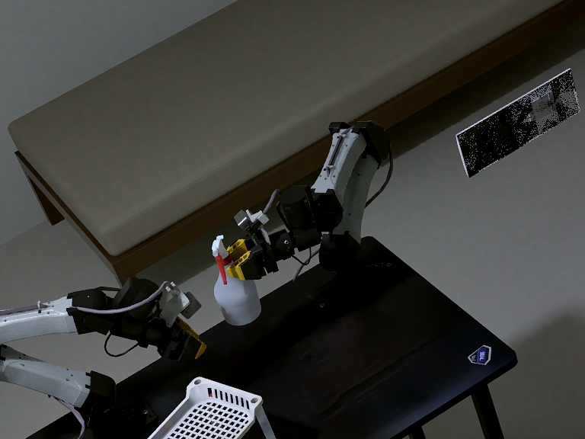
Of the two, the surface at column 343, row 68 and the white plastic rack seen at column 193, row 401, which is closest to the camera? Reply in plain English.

The white plastic rack seen at column 193, row 401, it seems.

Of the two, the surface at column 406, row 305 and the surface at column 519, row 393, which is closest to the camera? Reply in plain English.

The surface at column 406, row 305, it seems.

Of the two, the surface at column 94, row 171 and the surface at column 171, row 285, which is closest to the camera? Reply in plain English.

The surface at column 171, row 285, it seems.

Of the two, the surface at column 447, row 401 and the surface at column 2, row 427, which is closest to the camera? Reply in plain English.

The surface at column 447, row 401, it seems.

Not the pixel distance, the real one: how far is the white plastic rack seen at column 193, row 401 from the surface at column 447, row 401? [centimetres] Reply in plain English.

About 50 cm apart.

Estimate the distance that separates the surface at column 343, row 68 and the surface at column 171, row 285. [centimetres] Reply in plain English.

approx 184 cm

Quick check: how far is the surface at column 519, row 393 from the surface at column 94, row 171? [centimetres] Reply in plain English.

Straight line: 153 cm.

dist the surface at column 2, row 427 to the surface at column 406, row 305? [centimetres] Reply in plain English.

roughly 173 cm

